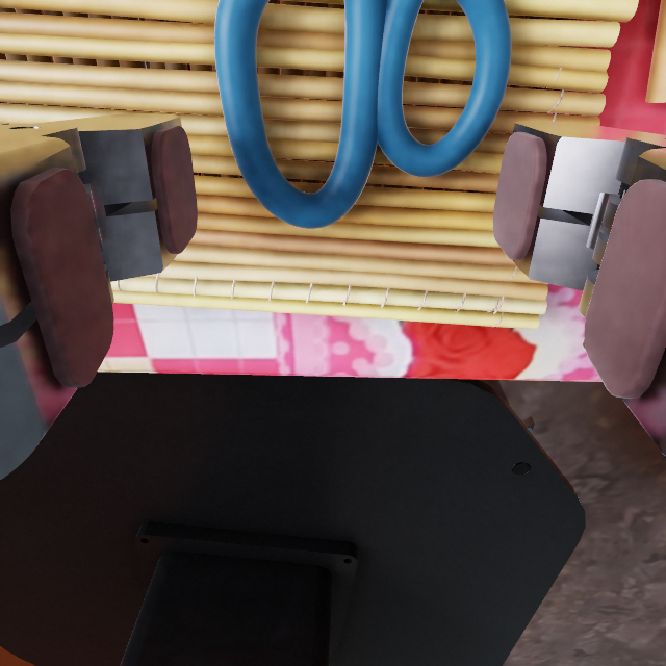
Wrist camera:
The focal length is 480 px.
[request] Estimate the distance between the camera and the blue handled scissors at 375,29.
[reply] About 13.5 centimeters
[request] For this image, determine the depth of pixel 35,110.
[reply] About 16.0 centimeters
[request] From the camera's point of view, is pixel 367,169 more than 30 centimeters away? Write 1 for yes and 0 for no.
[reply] 0
